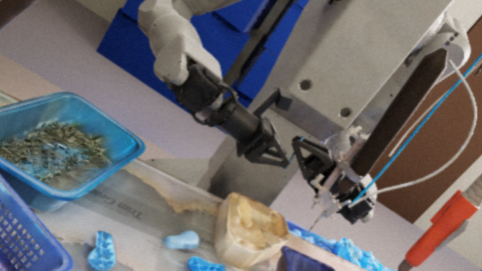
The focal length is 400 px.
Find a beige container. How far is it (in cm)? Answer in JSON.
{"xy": [251, 230], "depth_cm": 83.8}
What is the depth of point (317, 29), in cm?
93.8
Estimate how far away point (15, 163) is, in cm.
61.5
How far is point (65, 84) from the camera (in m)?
2.129
